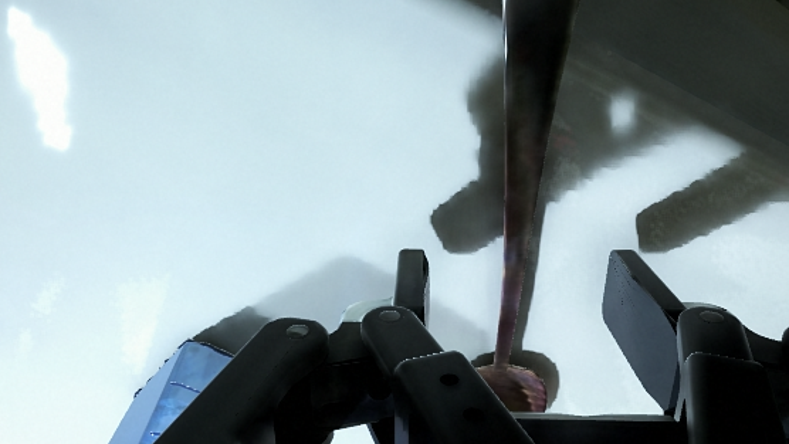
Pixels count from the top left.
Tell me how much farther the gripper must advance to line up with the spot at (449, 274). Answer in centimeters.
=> ~1.3 centimeters
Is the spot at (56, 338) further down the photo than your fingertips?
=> yes
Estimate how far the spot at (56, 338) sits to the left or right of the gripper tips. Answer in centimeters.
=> left by 15.5 centimeters
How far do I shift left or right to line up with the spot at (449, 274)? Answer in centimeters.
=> left by 1.7 centimeters
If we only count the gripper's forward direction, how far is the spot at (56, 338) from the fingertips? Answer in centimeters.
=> ~2.4 centimeters
